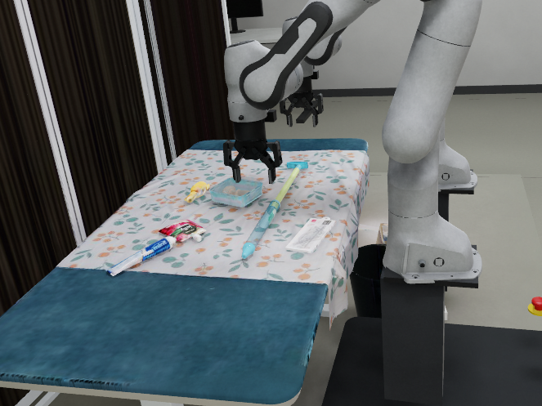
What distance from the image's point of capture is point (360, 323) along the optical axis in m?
2.04

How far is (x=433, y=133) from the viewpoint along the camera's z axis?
3.575 ft

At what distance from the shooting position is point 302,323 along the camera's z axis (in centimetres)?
116.3

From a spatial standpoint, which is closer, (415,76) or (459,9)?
(459,9)

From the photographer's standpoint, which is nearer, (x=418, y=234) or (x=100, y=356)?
(x=100, y=356)

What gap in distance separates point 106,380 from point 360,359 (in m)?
1.00

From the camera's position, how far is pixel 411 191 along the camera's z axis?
1.19 m

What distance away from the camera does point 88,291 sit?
1.37 m

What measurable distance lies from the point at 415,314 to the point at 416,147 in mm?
430

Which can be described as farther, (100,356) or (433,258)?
(433,258)

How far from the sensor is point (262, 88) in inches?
45.39

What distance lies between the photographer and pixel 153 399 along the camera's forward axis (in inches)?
42.02

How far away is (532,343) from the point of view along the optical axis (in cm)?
183.4

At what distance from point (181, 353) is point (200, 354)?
4.1cm

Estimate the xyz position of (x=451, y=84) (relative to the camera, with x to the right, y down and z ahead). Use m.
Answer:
(0.356, -0.234, 1.090)

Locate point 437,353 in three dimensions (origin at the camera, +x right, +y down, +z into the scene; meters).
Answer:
(0.390, 0.351, 1.323)

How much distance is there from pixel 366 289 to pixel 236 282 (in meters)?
0.86

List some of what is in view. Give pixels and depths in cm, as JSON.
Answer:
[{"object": "blue green toy", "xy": [258, 229], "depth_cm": 150.2}, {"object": "white package", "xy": [316, 232], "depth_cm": 150.3}, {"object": "red pouch", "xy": [179, 233], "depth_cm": 156.3}]
